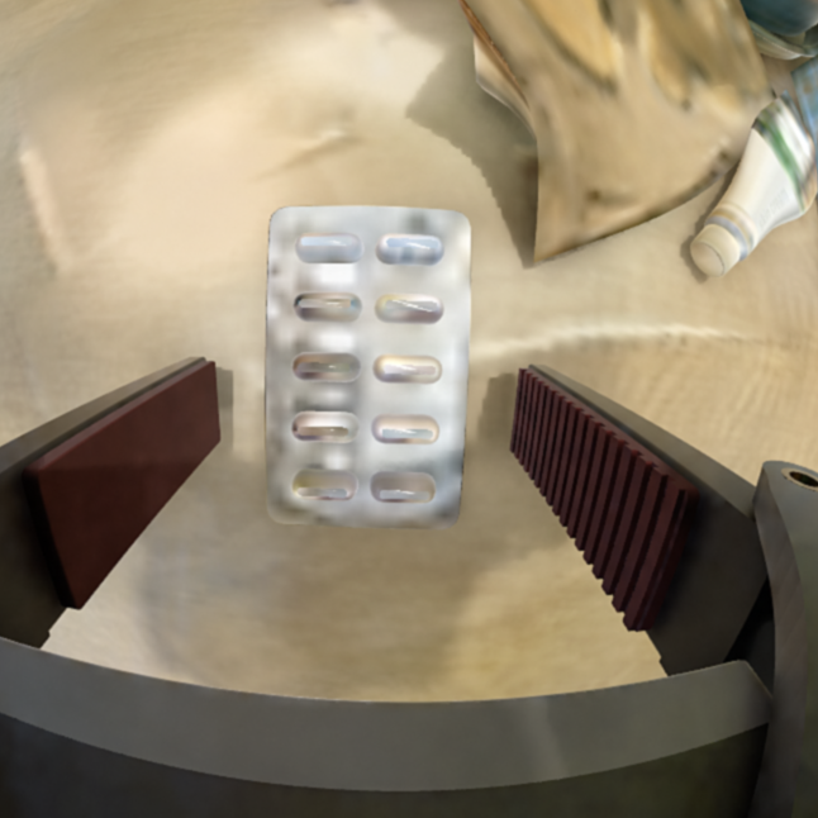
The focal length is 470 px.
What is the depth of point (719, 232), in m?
0.103
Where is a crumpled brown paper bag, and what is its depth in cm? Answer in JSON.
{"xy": [643, 79], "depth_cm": 9.4}
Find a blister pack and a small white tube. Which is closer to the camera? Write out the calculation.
Blister pack: at (370, 415), depth ≈ 13.3 cm
Small white tube: at (776, 185), depth ≈ 10.2 cm
Comparison: 10.2 < 13.3
Closer to the camera: small white tube
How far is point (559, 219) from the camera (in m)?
0.107
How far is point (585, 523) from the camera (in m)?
0.069
